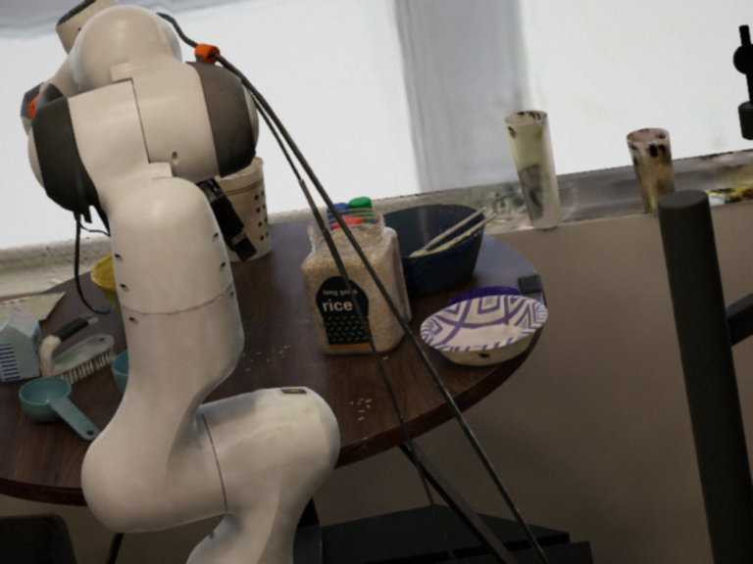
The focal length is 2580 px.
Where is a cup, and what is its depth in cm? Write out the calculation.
Pixel: (641, 148)
Opposite edges: (636, 174), (672, 165)
Size in the image = √((672 − 636)² + (174 − 165)²) = 37 px
True size ≈ 5.5 cm
Depth = focal length × true size ÷ size in the image = 2580 × 5.5 ÷ 37 = 383.5 cm
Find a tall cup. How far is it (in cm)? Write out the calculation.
Pixel: (542, 212)
Opposite edges: (524, 110), (544, 227)
Size in the image = √((544 − 524)² + (227 − 110)²) = 119 px
True size ≈ 17.8 cm
Depth = focal length × true size ÷ size in the image = 2580 × 17.8 ÷ 119 = 385.9 cm
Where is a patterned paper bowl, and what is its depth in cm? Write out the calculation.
Pixel: (509, 323)
Opposite edges: (426, 342), (546, 318)
Size in the image = √((546 − 426)² + (342 − 318)²) = 122 px
True size ≈ 14.0 cm
Depth = focal length × true size ÷ size in the image = 2580 × 14.0 ÷ 122 = 296.1 cm
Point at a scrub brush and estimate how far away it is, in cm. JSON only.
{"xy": [99, 350], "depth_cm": 313.0}
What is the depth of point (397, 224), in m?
3.271
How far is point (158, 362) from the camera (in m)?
2.427
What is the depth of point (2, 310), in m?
3.378
